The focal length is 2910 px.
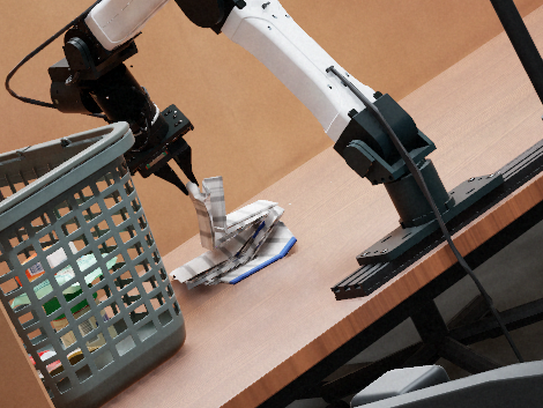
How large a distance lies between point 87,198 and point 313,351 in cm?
45.8

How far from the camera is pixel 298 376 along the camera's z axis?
3.211m

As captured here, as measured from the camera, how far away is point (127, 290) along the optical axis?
11.177 ft

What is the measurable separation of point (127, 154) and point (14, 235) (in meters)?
0.179

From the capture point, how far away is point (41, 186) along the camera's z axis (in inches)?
130.51

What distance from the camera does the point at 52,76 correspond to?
370.0cm

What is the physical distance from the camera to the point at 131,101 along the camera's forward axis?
3.634m

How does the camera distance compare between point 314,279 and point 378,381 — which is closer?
point 378,381

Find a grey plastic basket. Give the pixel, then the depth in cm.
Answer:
[93,149], 336.1 cm

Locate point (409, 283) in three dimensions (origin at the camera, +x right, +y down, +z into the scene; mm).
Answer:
(157, 91, 3312)

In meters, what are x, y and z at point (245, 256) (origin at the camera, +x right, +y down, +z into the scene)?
(-0.033, 0.067, 3.739)

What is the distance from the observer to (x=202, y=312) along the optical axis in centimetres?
362.3

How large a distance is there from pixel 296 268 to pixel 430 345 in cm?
186.4

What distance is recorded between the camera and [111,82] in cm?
362.3

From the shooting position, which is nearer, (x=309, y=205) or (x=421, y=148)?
(x=421, y=148)

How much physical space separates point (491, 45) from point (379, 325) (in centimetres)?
110.3

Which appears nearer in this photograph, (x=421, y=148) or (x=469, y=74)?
(x=421, y=148)

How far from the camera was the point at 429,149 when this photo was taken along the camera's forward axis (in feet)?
11.101
